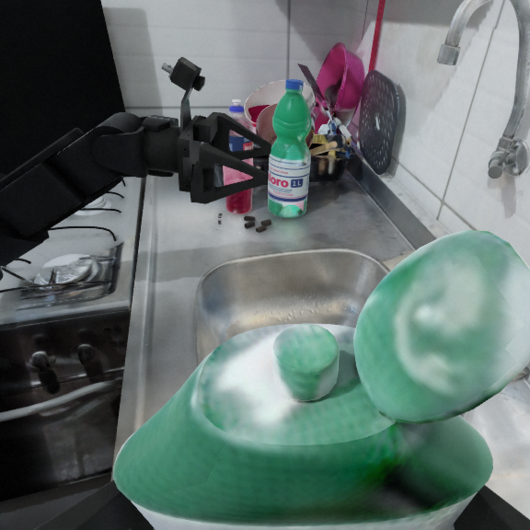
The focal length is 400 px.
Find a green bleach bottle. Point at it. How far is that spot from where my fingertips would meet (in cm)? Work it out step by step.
Where the fingertips would meet: at (307, 487), depth ≈ 10.0 cm
Green bleach bottle: at (289, 133), depth ≈ 78.2 cm
Forward = object depth − fingertip depth = 78.2 − 10.0 = 68.2 cm
Right of the fingertips ≈ -5.8 cm
Down from the fingertips ≈ -31.6 cm
Total distance = √(forward² + right² + down²) = √(68.2² + (-5.8)² + (-31.6)²) = 75.4 cm
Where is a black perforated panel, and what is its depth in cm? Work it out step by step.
Pixel: (376, 120)
Edge pixels: (373, 170), (383, 74)
Size in pixels = √((383 − 373)² + (170 − 74)²) = 97 px
True size ≈ 21.4 cm
Distance = focal length × true size ÷ size in pixels = 400 × 21.4 ÷ 97 = 88.2 cm
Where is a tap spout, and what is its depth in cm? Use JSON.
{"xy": [521, 87], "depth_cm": 50.3}
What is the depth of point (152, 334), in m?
0.58
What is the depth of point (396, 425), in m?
0.06
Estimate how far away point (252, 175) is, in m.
0.46
